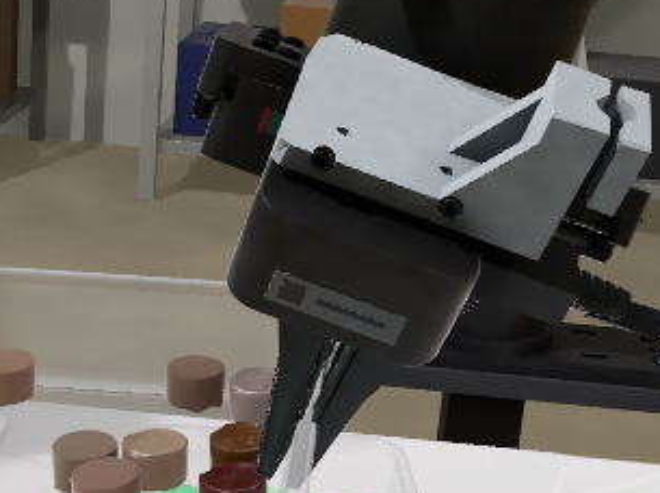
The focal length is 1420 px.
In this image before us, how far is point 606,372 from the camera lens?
776 millimetres

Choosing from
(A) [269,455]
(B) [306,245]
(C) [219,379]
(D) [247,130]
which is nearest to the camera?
(B) [306,245]

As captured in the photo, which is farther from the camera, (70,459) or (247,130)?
(70,459)

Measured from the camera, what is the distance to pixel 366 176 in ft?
0.82

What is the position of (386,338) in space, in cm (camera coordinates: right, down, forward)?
(1.0, 1.7, 25.6)

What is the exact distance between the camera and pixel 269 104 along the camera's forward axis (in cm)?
30.6

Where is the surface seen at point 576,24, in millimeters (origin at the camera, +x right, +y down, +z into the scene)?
(55, -49, 321)

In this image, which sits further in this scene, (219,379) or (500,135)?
(219,379)

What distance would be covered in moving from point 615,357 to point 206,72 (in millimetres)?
525

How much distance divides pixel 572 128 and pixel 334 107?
47 mm

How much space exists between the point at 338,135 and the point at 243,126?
0.06 m

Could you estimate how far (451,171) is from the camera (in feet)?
0.85

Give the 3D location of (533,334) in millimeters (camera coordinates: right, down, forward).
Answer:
(111, 48, 783)

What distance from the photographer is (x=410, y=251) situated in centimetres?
24.8

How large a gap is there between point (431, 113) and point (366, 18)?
0.173 feet

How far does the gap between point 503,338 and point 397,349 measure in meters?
0.53

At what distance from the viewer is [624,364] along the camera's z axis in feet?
2.56

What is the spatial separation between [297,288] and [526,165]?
4.5cm

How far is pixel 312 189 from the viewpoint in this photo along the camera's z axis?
0.25 metres

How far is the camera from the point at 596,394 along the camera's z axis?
0.77 meters

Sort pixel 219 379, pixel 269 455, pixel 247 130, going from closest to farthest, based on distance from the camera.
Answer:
1. pixel 247 130
2. pixel 269 455
3. pixel 219 379

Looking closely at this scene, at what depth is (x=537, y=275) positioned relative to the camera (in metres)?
0.26

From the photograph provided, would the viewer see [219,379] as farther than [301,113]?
Yes
